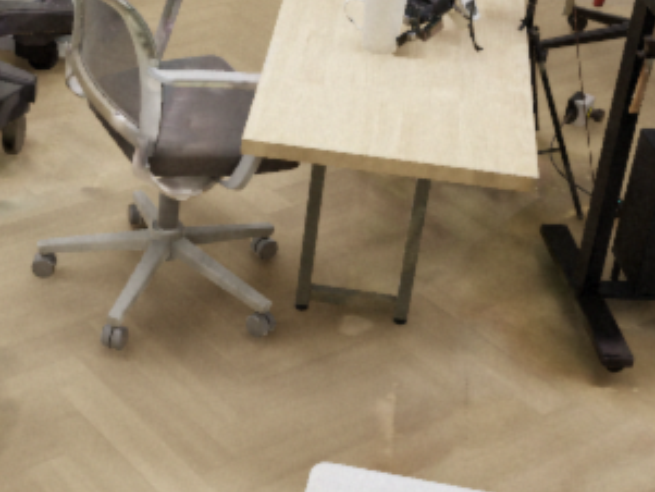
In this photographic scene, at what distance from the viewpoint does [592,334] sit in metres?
3.262

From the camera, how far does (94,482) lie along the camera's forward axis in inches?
108.18

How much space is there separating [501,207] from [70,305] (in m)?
1.218

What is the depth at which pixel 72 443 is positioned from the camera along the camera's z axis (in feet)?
9.313

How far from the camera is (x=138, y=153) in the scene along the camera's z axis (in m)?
2.887

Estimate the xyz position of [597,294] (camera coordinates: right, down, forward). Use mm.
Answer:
(611, 112, 3403)

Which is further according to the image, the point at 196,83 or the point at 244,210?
the point at 244,210

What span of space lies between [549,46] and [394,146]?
218.7cm

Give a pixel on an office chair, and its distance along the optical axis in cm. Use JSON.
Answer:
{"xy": [116, 51], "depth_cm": 289.2}

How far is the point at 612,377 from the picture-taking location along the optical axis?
10.665 ft

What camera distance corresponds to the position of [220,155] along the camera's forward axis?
9.768ft

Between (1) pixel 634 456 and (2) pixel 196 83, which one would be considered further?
(1) pixel 634 456

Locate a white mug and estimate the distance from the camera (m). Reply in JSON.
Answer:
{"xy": [384, 25], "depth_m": 2.881}

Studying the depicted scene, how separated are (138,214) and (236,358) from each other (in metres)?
0.575

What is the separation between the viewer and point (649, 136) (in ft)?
11.099

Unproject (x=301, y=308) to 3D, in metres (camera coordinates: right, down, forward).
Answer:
(-0.060, 0.141, 3.330)

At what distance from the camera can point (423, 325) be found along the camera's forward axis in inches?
131.58

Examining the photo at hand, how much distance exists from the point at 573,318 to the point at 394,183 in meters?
0.696
